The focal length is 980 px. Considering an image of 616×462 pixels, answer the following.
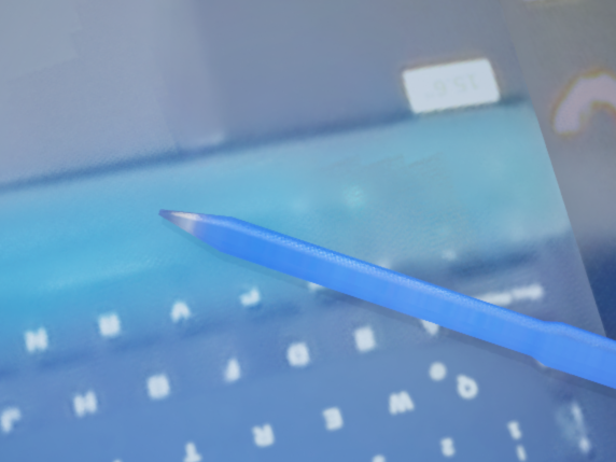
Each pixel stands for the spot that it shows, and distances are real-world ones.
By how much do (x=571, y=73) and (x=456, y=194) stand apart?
6.4 centimetres

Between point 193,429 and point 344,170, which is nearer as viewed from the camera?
point 193,429

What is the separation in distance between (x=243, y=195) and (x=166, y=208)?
0.068ft

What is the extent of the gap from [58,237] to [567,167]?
0.481 ft

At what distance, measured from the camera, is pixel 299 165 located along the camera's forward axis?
0.868ft

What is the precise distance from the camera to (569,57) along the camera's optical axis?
30.1 centimetres

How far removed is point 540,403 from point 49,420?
0.123m

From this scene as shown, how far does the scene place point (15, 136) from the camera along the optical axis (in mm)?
259

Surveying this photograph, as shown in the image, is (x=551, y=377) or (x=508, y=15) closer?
(x=551, y=377)

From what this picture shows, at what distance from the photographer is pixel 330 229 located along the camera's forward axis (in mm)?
260

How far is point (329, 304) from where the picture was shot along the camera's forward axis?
0.254 m

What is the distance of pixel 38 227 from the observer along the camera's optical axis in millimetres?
253

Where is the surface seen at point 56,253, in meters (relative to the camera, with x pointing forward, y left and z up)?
(0.251, 0.064, -0.006)

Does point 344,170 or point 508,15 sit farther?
point 508,15

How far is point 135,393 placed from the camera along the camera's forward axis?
0.797 feet

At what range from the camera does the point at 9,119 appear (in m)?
0.260

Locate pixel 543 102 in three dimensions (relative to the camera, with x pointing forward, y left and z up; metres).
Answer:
(0.295, -0.071, 0.038)
